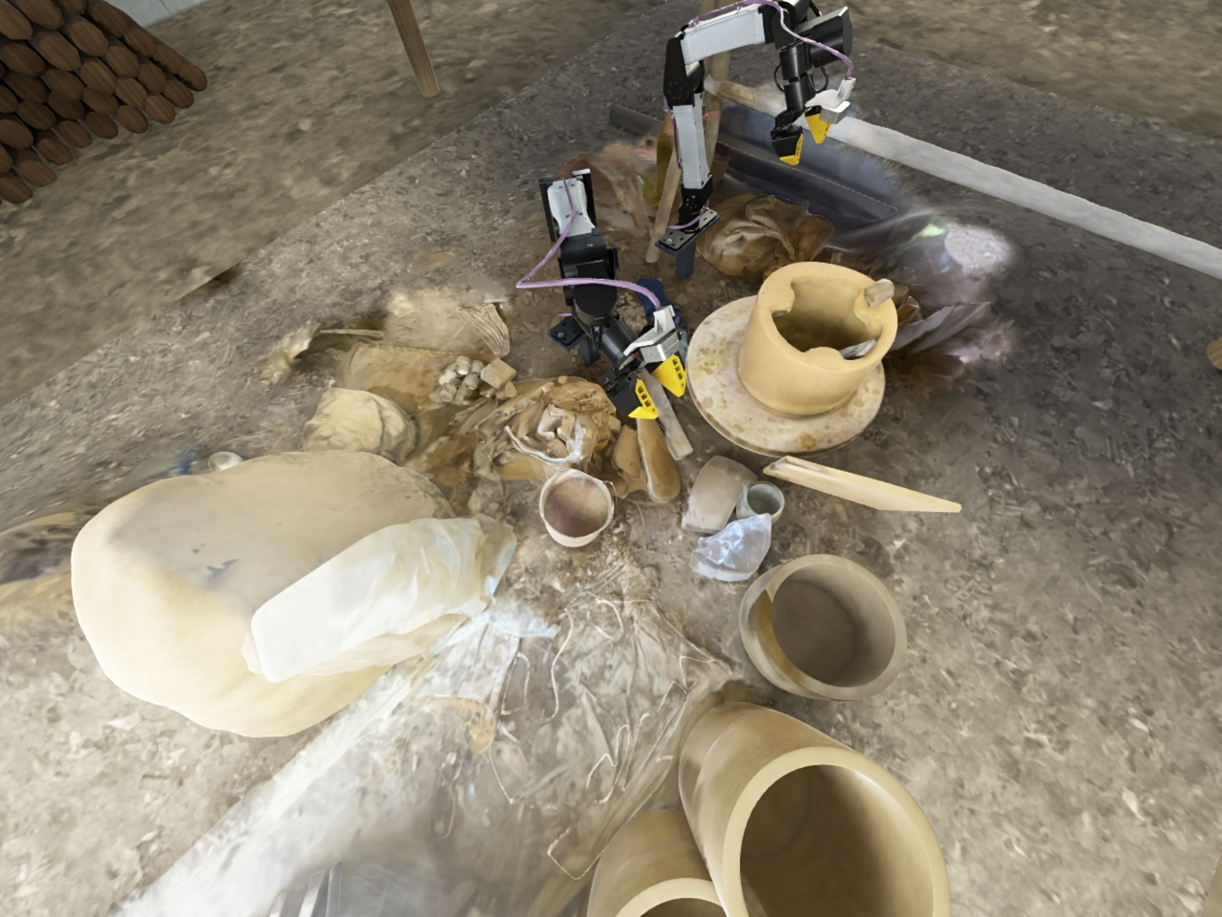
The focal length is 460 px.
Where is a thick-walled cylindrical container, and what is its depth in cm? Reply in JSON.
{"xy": [818, 626], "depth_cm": 101.1}
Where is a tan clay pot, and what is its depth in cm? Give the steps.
Location: (772, 353)
Opposite edges: (793, 413), (842, 266)
Span in the image = √((842 − 793)² + (413 − 266)²) = 155 px
True span ≈ 32.1 cm
Depth = focal length × true span ÷ span in the image = 460 × 32.1 ÷ 155 = 95.3 cm
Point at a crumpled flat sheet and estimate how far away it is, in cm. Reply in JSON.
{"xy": [581, 734], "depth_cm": 99.0}
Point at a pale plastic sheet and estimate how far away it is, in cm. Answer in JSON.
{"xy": [397, 582], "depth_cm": 83.4}
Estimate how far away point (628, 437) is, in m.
1.143
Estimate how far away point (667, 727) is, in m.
0.982
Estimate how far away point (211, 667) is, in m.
0.712
